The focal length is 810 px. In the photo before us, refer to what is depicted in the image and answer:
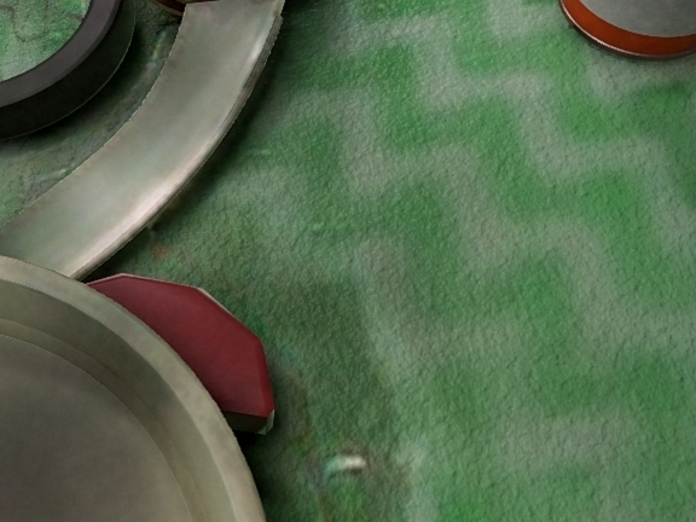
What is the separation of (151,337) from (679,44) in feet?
0.755

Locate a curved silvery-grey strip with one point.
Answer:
[115, 193]

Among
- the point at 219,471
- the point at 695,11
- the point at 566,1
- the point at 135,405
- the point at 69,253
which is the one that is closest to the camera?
the point at 219,471

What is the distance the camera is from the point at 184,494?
8.88 inches

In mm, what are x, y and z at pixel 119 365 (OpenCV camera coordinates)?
(-67, 31, 234)

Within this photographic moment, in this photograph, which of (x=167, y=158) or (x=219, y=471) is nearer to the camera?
(x=219, y=471)

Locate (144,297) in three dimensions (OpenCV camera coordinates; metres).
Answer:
(-0.064, 0.012, 0.253)

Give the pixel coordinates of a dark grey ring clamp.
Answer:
(102, 46)

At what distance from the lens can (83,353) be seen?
0.240 m

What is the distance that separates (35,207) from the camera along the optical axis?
283 mm

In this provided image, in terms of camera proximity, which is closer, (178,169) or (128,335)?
(128,335)

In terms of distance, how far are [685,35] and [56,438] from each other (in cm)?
26.7

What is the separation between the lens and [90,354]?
0.784ft

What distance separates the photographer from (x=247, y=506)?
0.688 ft

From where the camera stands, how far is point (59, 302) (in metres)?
0.233

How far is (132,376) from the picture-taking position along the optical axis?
0.233 metres

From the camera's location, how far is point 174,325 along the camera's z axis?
0.813 ft

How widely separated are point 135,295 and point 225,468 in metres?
0.069
